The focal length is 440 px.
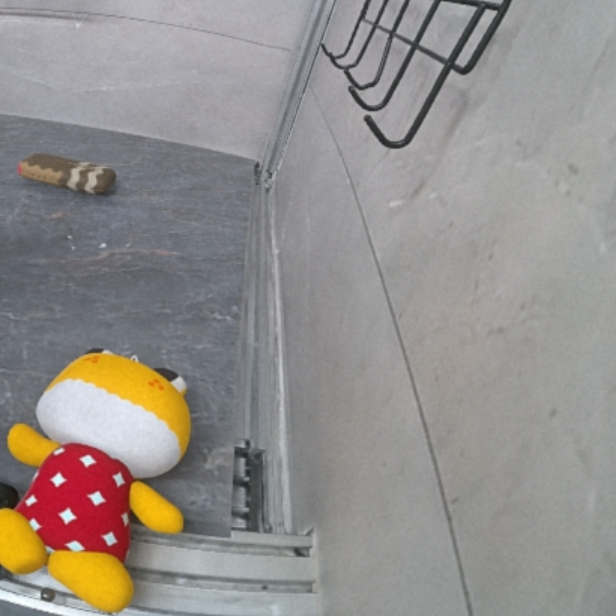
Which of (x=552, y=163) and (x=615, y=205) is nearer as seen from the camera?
(x=615, y=205)

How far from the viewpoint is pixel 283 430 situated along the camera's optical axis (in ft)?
1.462

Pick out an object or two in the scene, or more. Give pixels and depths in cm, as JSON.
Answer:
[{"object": "black wire hook rack", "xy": [463, 41], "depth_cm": 19.1}, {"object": "yellow plush toy", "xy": [77, 496], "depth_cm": 23.0}, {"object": "brown striped pouch", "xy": [95, 179], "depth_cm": 55.9}]

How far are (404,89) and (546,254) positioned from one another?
23.2cm

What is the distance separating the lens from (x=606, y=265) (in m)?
0.121

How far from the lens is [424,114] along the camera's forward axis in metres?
0.218

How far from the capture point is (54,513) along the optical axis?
0.217 m

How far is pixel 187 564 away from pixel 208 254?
1.259ft

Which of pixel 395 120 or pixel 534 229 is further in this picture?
pixel 395 120

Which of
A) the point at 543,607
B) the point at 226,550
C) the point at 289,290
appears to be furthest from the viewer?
the point at 289,290

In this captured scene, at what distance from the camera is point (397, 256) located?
0.288 m

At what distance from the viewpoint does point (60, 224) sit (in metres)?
0.509

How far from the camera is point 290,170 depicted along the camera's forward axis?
0.760 m

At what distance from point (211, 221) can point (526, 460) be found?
558mm

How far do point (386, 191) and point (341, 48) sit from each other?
376 millimetres

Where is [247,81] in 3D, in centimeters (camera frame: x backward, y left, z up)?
(-77.4, 11.7, 43.8)

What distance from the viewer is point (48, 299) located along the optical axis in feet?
1.355

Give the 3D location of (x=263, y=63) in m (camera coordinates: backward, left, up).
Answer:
(-0.753, 0.083, 0.465)
